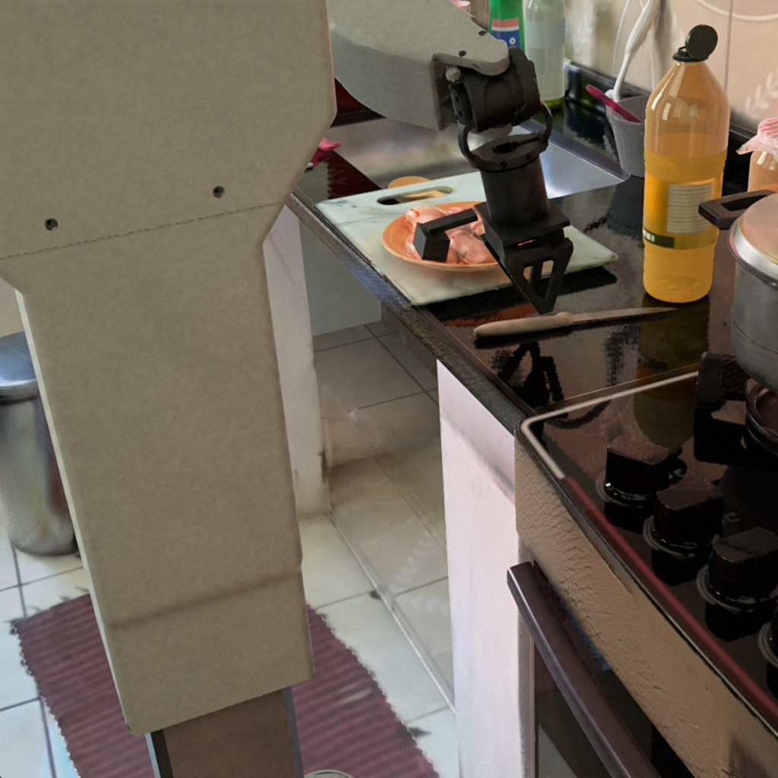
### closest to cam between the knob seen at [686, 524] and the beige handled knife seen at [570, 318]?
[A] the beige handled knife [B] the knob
[B]

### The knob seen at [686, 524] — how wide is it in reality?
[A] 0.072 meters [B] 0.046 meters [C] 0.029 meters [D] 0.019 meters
[B]

